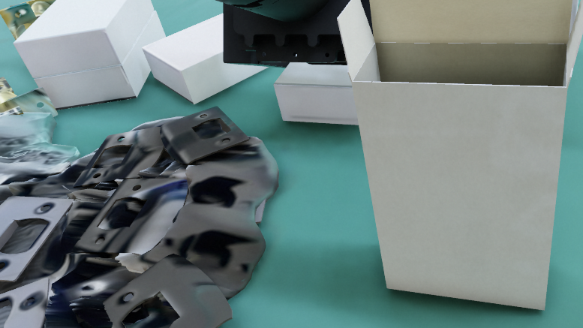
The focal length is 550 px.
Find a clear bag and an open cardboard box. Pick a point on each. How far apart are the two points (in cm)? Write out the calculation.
Clear bag: at (27, 144), depth ≈ 38.7 cm
Open cardboard box: at (458, 206), depth ≈ 21.2 cm
Gap across the image ≈ 27.8 cm
Depth gap = 38.7 - 21.2 = 17.5 cm
Distance = sqrt(gap across the image^2 + depth gap^2) = sqrt(27.8^2 + 17.5^2) = 32.8 cm
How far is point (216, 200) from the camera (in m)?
0.312
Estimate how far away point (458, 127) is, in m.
0.189
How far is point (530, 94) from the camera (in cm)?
17.4
